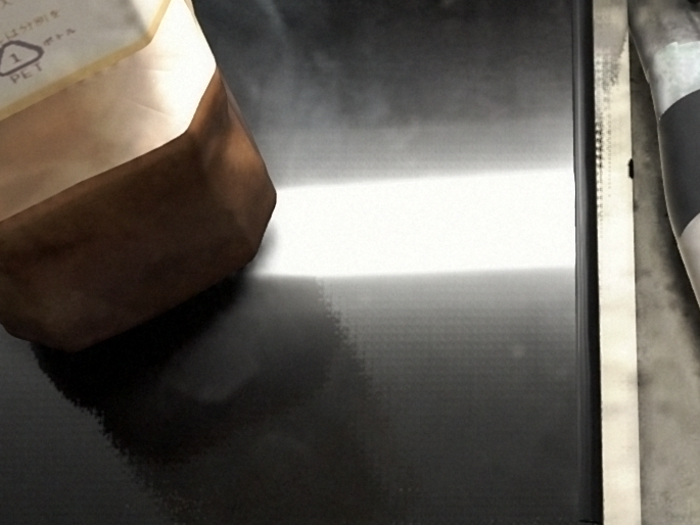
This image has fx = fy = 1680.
So how far away from us is pixel (403, 308) in this picture?
=> 31.7 cm
What distance is there between pixel (403, 308) and pixel (490, 43)?
=> 6.1 cm
Depth-wise, which is further back, pixel (661, 246) or pixel (483, 113)?
=> pixel (661, 246)
Estimate the distance from the camera to pixel (2, 435).
=> 32.1 cm
How far off is pixel (514, 13) from whoever took this picture?
=> 34.2 cm
